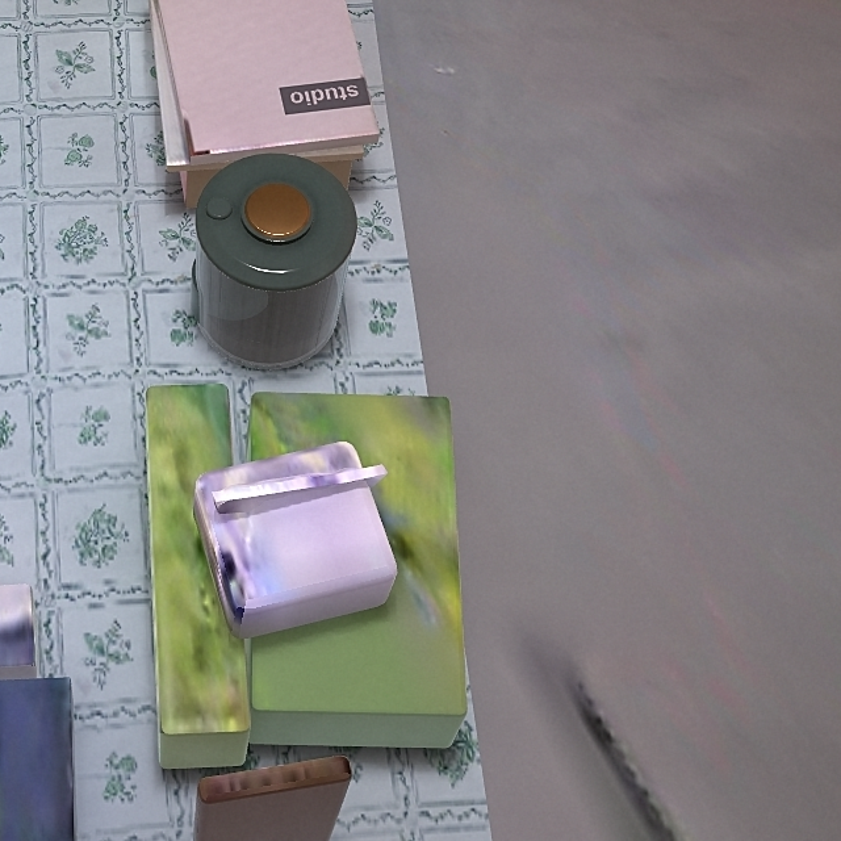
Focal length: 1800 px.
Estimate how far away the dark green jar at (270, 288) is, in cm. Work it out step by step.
Physical size ≈ 18.5 cm
Opposite edges: (264, 368), (282, 153)
Size in the image = √((282 − 264)² + (368 − 153)²) = 216 px
Depth = focal length × physical size ÷ size in the image = 1800 × 18.5 ÷ 216 = 154.2 cm
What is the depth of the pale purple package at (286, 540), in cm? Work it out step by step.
Physical size ≈ 13.1 cm
Opposite edges: (206, 560), (379, 518)
Size in the image = √((379 − 206)² + (560 − 518)²) = 178 px
Depth = focal length × physical size ÷ size in the image = 1800 × 13.1 ÷ 178 = 132.5 cm
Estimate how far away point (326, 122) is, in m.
1.555
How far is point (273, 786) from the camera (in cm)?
118.9
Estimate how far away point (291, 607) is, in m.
1.299
